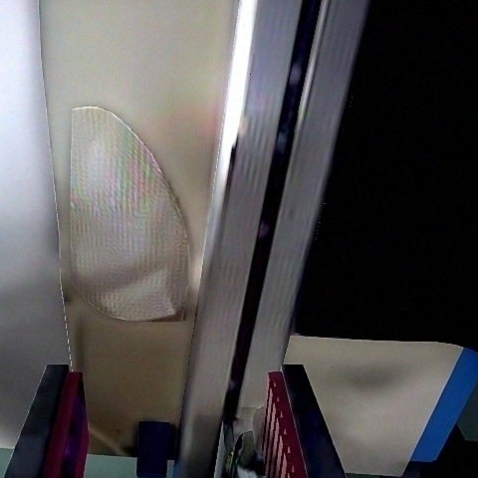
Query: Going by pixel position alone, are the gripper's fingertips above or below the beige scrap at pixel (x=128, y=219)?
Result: below
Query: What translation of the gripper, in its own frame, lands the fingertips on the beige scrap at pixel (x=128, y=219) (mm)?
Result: left 32 millimeters, down 92 millimeters, forward 266 millimeters
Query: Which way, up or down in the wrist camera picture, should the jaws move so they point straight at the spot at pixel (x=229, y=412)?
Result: down
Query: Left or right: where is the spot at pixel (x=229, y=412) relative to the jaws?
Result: right
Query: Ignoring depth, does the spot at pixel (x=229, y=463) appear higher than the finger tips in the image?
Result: no
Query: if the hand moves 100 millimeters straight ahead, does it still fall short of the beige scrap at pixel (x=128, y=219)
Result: yes
